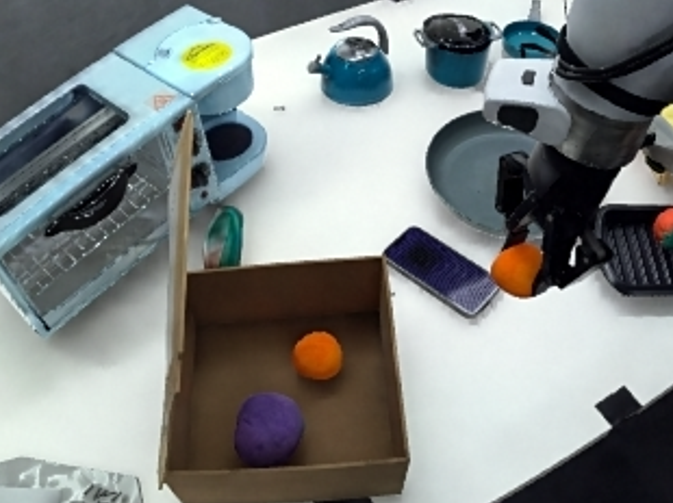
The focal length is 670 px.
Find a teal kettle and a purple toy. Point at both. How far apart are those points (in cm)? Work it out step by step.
Teal kettle: at (376, 87), depth ≈ 105.0 cm
Purple toy: at (276, 426), depth ≈ 65.7 cm
Offset in the image plane ≈ 45.0 cm
Depth offset = 105.0 - 65.7 = 39.3 cm
Total distance = √(offset in the image plane² + depth offset²) = √(45.0² + 39.3²) = 59.7 cm
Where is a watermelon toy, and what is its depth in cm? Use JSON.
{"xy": [231, 246], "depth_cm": 84.4}
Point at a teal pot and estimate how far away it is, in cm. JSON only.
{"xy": [441, 59], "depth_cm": 104.1}
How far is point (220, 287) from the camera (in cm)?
75.6
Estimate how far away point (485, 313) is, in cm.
79.7
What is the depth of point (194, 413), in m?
0.74
